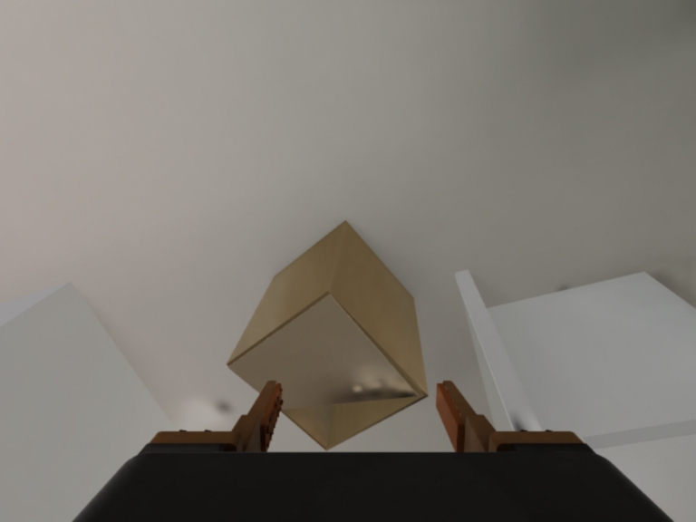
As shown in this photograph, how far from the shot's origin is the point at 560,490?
91mm

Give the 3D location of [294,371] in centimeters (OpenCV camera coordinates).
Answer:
(-9.6, 19.6, 68.1)

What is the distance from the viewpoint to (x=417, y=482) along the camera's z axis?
3.69 inches

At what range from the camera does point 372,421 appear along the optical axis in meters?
0.730

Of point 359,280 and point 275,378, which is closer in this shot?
point 275,378

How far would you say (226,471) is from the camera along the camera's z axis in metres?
0.097

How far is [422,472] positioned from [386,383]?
0.604m

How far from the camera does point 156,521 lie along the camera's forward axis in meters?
0.082

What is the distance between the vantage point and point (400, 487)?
0.092 metres

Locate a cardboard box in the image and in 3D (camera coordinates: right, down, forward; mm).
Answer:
(304,326), at (-73, 110, 638)

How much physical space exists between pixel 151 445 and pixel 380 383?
59.8cm

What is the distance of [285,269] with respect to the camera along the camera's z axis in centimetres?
96.2

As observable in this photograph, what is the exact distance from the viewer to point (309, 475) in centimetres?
9.6

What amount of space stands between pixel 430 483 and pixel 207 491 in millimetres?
53

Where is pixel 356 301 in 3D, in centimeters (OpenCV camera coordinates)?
(1.5, 7.2, 67.9)

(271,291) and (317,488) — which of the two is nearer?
(317,488)

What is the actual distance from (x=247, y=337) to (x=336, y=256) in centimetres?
22.8

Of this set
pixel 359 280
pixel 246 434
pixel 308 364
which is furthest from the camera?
pixel 359 280
